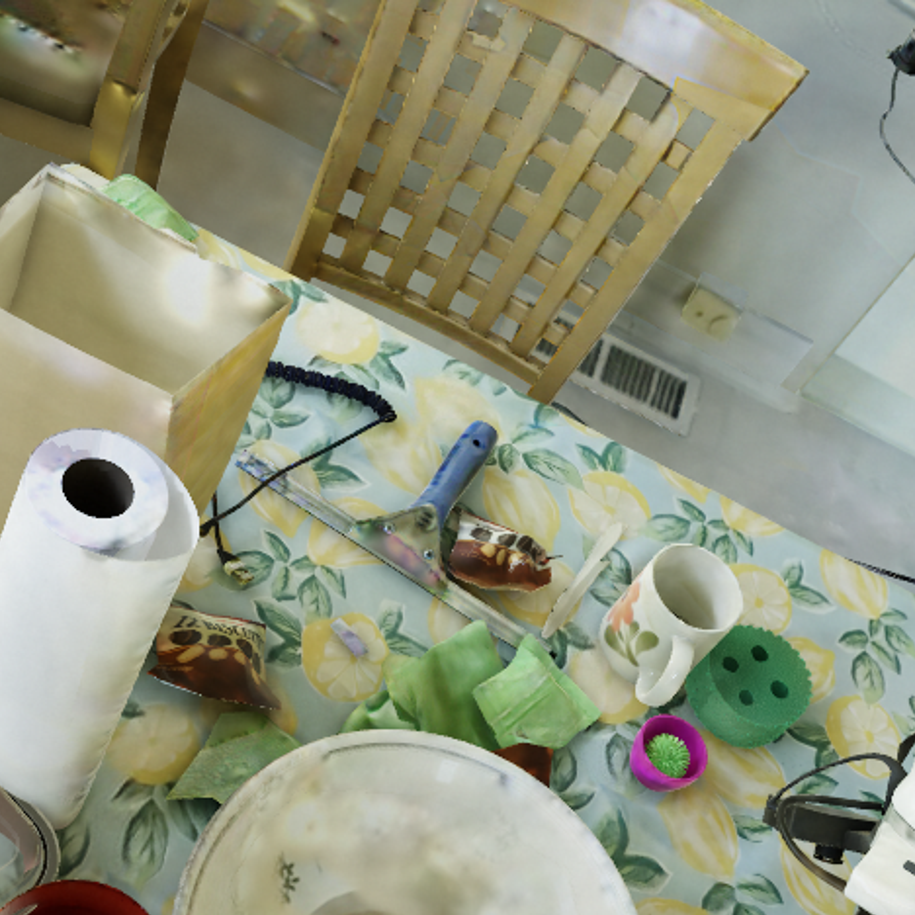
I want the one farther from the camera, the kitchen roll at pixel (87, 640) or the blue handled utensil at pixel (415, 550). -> the blue handled utensil
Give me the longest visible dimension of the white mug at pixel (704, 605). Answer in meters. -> 0.12 m
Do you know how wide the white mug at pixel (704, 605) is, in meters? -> 0.08 m
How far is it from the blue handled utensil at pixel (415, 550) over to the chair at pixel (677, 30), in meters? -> 0.63 m
